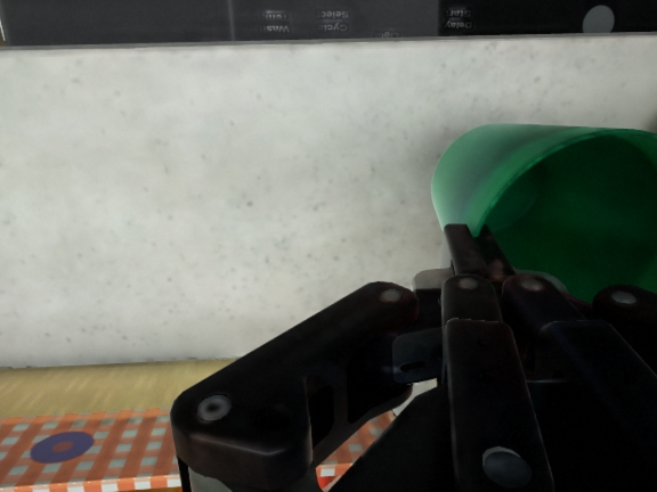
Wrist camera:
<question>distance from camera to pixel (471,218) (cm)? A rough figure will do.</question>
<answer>16 cm</answer>
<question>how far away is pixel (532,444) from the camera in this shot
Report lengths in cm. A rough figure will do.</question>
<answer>7 cm</answer>
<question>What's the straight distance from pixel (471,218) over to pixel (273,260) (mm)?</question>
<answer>130 mm</answer>
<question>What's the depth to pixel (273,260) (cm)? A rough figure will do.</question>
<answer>27 cm</answer>
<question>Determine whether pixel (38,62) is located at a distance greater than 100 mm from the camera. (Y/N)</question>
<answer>Y</answer>
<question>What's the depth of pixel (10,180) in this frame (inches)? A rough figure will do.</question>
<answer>9 in</answer>
